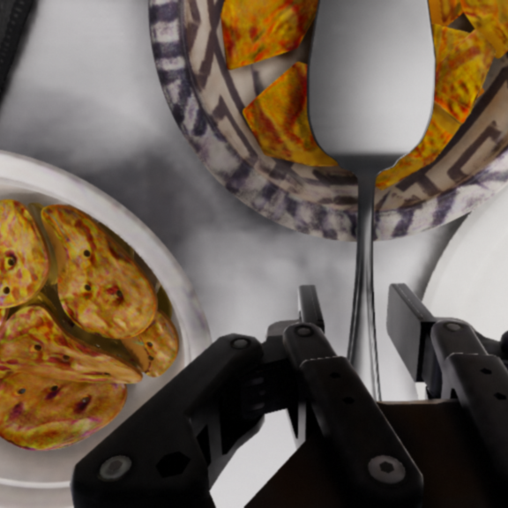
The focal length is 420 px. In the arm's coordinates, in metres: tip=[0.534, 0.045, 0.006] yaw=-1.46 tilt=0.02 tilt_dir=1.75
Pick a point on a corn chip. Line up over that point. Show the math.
Corn chip: at (453, 90)
Going straight down, the gripper lands at: (338, 270)
Offset right in the image ≈ 0.040 m
Offset up in the image ≈ 0.082 m
Image right, in the arm's axes = (cos(yaw), sin(yaw)) = (cos(-1.46), sin(-1.46)) = (0.111, -0.994)
Image up, in the arm's axes = (-sin(yaw), cos(yaw)) = (0.994, 0.111)
Move = offset right · image right + offset up · image up = 0.040 · (0.111, -0.994) + 0.082 · (0.994, 0.111) = (0.086, -0.031) m
New position = tip + move = (0.534, 0.045) + (0.086, -0.031) = (0.620, 0.014) m
Length of the move = √(0.086² + (-0.031)²) = 0.091 m
Already lined up (within 0.02 m)? 0.091 ≥ 0.02, so no
